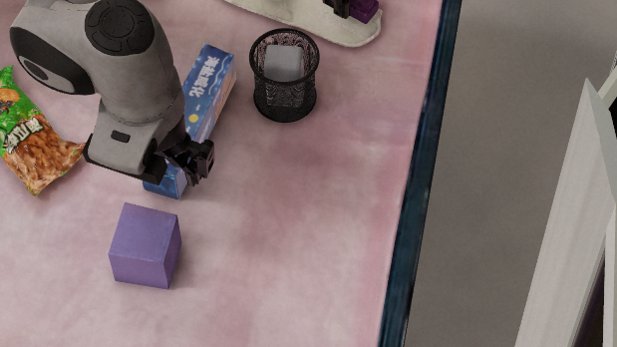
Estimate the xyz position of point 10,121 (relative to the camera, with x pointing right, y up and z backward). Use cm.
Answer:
(-38.7, 6.8, -193.7)

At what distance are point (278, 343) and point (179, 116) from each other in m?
0.33

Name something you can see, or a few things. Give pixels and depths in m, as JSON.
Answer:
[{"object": "black mesh pen holder", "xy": [261, 94], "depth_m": 1.949}, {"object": "purple cube", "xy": [147, 234], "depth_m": 1.810}]

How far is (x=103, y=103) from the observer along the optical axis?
5.370 ft

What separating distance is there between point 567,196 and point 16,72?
1315 mm

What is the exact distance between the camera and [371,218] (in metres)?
1.90

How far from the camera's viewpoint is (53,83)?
5.239 ft

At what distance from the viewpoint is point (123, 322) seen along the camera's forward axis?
182.8 cm

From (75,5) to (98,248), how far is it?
426 mm

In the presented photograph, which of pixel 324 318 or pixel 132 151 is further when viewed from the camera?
pixel 324 318

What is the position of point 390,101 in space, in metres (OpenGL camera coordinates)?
(0.110, 0.097, -1.996)

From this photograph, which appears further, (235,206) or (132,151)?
(235,206)

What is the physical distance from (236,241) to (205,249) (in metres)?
0.04

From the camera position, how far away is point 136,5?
153.1 cm

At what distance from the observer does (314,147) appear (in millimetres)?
1959

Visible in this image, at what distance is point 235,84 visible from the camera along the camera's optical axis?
6.603 feet

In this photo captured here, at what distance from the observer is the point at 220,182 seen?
6.337ft

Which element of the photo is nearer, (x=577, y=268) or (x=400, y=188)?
(x=577, y=268)
